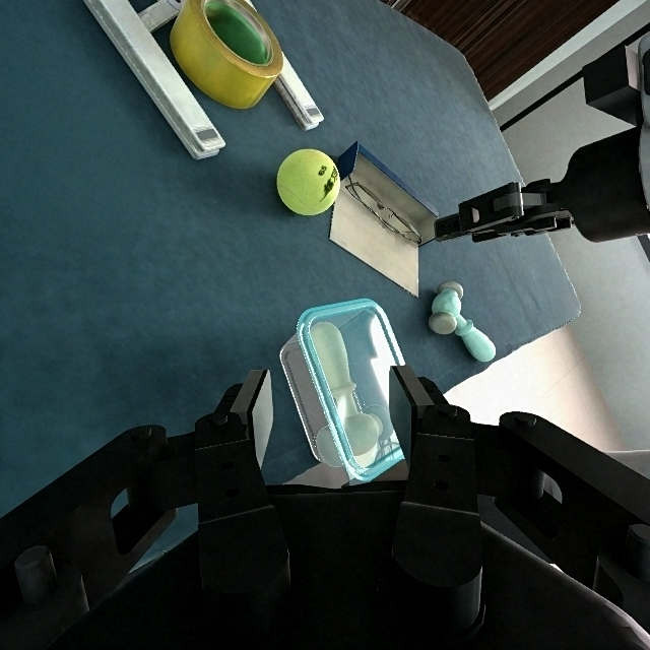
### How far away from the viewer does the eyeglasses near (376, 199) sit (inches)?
About 20.8 inches.

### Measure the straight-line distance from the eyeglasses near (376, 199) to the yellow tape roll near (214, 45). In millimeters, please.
About 238 millimeters.

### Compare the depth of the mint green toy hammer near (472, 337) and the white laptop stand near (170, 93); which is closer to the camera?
The white laptop stand.

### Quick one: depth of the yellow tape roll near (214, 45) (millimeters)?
About 393 millimeters.

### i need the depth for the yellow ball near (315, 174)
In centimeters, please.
About 41.2 centimeters.

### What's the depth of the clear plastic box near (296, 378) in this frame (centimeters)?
About 36.3 centimeters.

